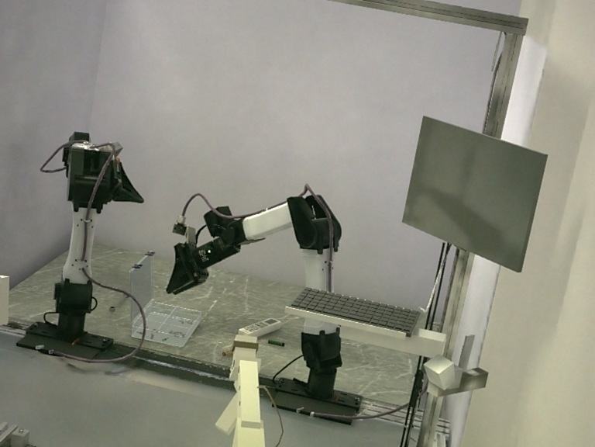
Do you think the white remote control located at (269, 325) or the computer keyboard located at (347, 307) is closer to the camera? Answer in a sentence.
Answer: From the camera's viewpoint, the closer of the white remote control located at (269, 325) and the computer keyboard located at (347, 307) is the computer keyboard.
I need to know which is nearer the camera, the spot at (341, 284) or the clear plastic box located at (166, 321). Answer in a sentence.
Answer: In this photo, of the spot at (341, 284) and the clear plastic box located at (166, 321), the one closer to the camera is the clear plastic box located at (166, 321).
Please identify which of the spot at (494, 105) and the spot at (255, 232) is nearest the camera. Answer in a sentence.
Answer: Weighing the spot at (494, 105) against the spot at (255, 232) for camera distance, the nearer is the spot at (494, 105).
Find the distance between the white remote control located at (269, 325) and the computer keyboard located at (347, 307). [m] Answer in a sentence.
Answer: Between the white remote control located at (269, 325) and the computer keyboard located at (347, 307), the distance is 0.78 m.
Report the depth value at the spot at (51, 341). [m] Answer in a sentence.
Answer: The spot at (51, 341) lies at roughly 2.38 m from the camera.
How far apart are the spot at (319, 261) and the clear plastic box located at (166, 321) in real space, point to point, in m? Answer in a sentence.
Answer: Measured point to point, the spot at (319, 261) and the clear plastic box located at (166, 321) are 0.51 m apart.
